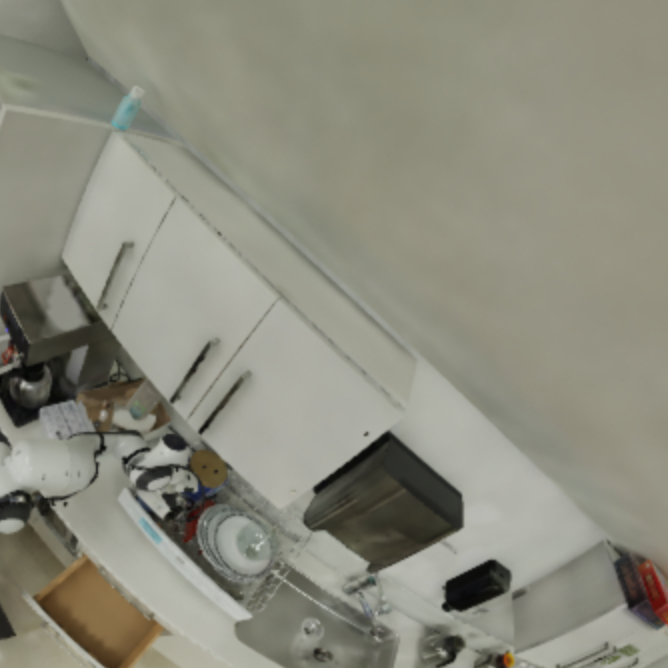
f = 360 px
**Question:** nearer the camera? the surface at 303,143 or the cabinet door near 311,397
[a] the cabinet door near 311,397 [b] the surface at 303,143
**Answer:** [b] the surface at 303,143

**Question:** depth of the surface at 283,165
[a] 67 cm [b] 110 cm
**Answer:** [a] 67 cm

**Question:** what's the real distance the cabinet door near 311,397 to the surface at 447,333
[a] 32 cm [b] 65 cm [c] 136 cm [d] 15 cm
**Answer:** [a] 32 cm

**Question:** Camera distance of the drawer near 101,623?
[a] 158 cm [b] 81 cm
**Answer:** [b] 81 cm

